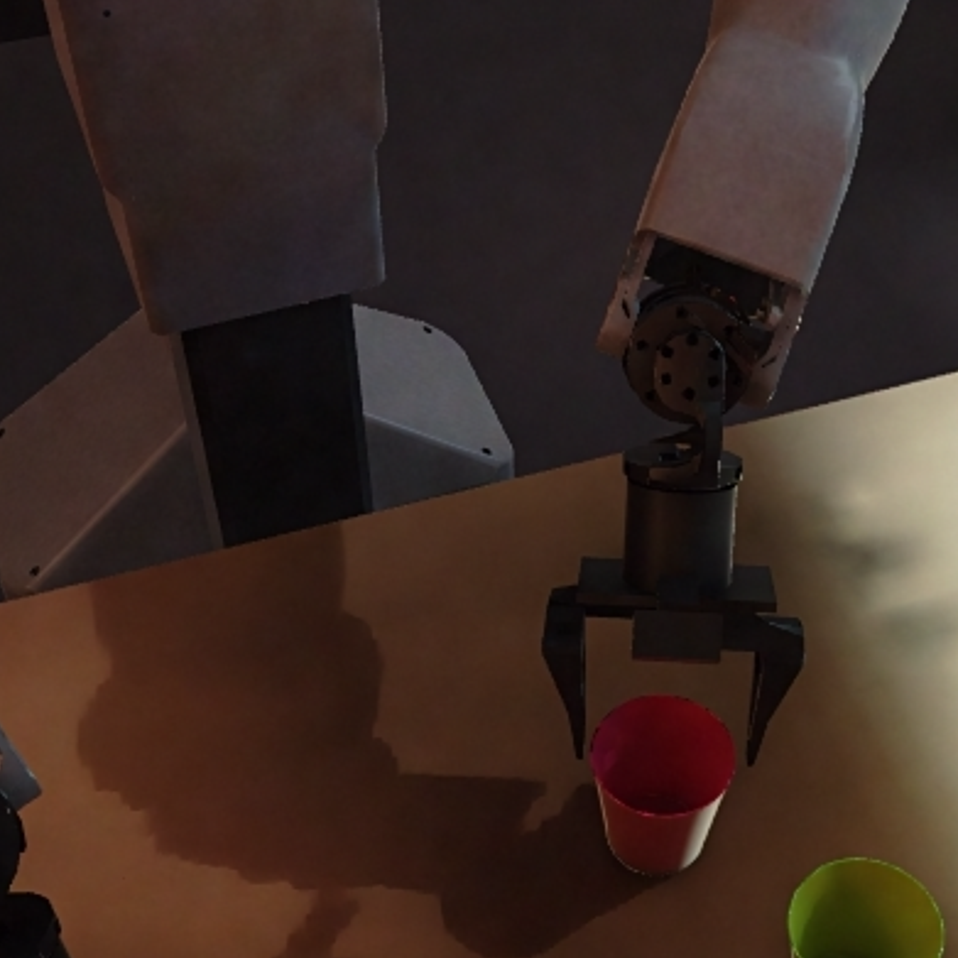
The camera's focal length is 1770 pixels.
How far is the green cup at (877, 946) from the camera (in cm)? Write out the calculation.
Real size ≈ 7.7 cm
Opposite edges: (791, 953), (942, 941)
Apparent size = √((942 − 791)² + (953 − 941)²) = 151 px
Depth = focal length × real size / apparent size = 1770 × 7.7 / 151 = 90.3 cm
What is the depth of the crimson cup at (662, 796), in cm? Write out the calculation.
Real size ≈ 9.8 cm
Opposite edges: (662, 695), (662, 874)
Apparent size = 874 − 695 = 179 px
Depth = focal length × real size / apparent size = 1770 × 9.8 / 179 = 96.9 cm
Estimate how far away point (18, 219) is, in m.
2.451
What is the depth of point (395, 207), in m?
2.501
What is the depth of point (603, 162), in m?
2.587
